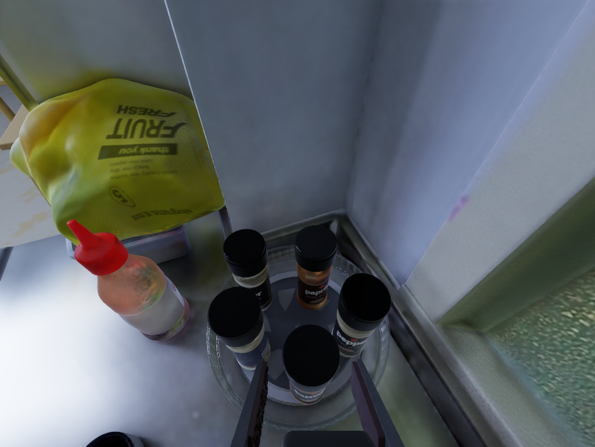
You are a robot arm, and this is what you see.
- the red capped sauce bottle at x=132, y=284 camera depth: 24 cm
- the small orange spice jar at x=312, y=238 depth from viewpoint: 25 cm
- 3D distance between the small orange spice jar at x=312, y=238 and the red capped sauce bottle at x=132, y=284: 17 cm
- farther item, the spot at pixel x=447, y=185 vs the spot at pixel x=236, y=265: the spot at pixel x=236, y=265
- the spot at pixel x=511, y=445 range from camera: 21 cm
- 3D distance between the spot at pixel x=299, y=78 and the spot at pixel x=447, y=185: 15 cm
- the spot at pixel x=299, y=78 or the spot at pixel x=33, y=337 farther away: the spot at pixel x=33, y=337
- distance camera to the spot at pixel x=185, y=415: 26 cm
